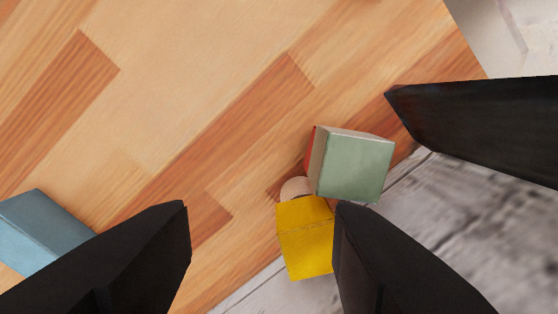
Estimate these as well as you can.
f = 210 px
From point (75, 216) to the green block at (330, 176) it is 0.189 m.
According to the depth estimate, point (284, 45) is 0.132 m from the camera.
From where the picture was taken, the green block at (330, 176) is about 0.093 m away.
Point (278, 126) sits 0.145 m from the camera.
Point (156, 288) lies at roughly 0.055 m from the camera.
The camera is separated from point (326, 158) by 0.091 m.
